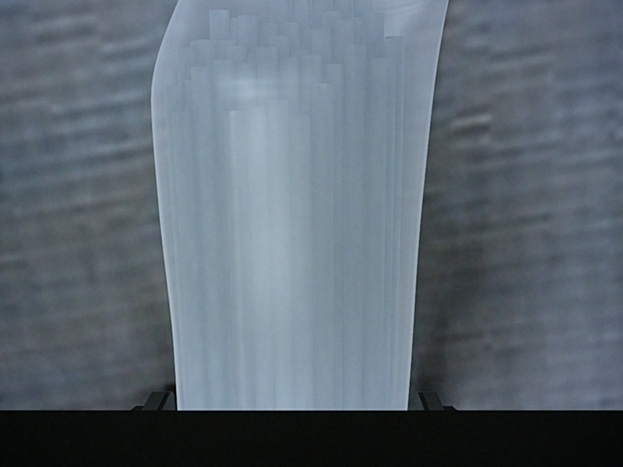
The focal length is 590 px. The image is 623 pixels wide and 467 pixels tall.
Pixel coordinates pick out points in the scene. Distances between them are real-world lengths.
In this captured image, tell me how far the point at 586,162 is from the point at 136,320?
0.537 feet

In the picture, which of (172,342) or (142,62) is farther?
(172,342)

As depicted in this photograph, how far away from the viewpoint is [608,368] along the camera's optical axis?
21.1 cm

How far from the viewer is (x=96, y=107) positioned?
0.632ft

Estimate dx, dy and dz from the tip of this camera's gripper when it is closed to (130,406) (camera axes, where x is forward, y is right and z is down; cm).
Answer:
(0.1, -6.0, 0.0)

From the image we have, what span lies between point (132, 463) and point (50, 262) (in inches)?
6.75

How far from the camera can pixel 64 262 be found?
20.4cm

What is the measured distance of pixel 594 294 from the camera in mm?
205

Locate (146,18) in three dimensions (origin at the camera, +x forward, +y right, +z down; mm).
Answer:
(186, -52, -68)

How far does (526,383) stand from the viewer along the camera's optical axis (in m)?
0.213

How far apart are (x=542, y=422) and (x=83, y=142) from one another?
0.176 m

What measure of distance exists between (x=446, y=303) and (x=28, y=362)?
0.152 m

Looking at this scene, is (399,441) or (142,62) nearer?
(399,441)

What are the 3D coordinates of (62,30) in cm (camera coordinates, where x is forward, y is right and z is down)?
(18.8, -7.9, -6.5)

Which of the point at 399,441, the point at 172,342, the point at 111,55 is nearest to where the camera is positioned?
the point at 399,441

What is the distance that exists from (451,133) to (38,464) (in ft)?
0.549

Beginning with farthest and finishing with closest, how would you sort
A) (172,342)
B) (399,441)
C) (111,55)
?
(172,342) > (111,55) > (399,441)

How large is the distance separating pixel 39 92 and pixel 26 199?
36 millimetres

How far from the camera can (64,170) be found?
0.197 metres

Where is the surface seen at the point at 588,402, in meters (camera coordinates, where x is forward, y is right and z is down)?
(0.214, 0.101, 0.061)

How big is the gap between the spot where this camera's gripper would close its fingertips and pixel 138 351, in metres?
0.060

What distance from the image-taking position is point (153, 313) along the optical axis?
8.19 inches

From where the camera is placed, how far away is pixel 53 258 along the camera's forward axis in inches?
8.04

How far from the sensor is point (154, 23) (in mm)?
187

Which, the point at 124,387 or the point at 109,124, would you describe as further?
the point at 124,387

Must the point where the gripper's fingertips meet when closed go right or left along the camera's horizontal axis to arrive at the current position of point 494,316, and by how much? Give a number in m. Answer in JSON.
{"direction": "right", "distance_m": 0.071}
